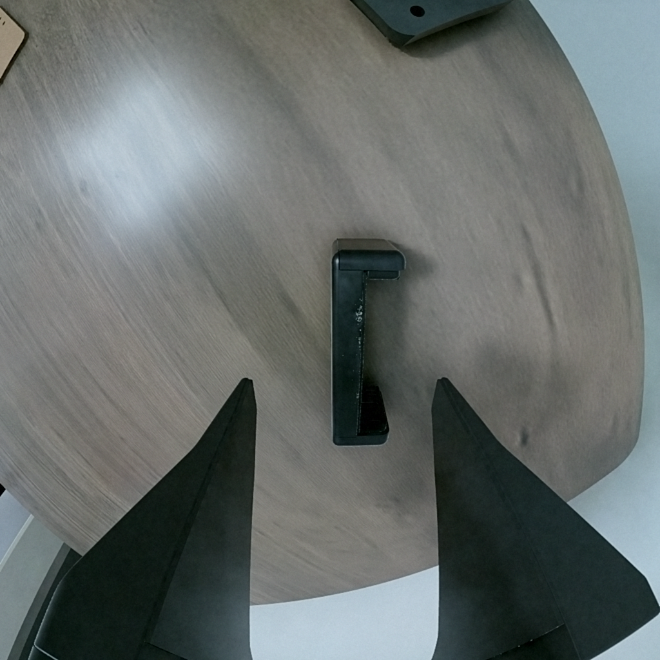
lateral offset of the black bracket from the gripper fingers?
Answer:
right 1.0 centimetres
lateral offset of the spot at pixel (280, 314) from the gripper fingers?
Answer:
left 2.7 centimetres
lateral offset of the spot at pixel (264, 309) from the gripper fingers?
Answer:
left 3.4 centimetres
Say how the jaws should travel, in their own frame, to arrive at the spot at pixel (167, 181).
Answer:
left 7.7 centimetres, up 6.3 centimetres, forward 6.5 centimetres
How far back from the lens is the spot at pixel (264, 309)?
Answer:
about 14.6 centimetres
